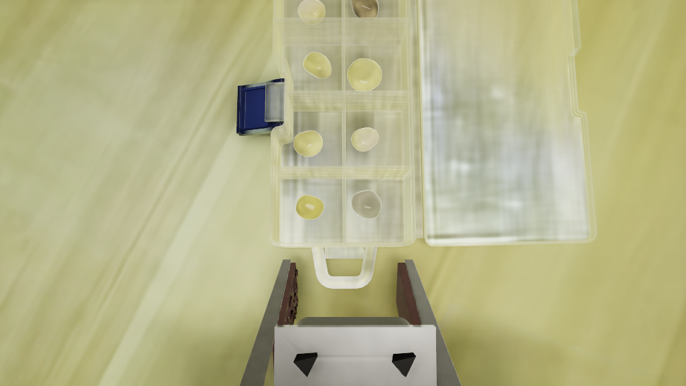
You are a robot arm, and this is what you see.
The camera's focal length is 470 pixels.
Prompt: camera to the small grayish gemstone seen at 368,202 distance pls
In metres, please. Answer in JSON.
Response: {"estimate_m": 0.218}

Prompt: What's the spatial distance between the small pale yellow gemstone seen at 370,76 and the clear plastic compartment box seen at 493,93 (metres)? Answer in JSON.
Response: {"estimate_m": 0.059}

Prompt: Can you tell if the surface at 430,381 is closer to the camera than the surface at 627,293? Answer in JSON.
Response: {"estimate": true}

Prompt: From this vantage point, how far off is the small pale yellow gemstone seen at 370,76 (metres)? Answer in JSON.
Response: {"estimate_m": 0.229}

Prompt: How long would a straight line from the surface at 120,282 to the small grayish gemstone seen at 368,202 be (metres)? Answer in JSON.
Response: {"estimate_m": 0.124}

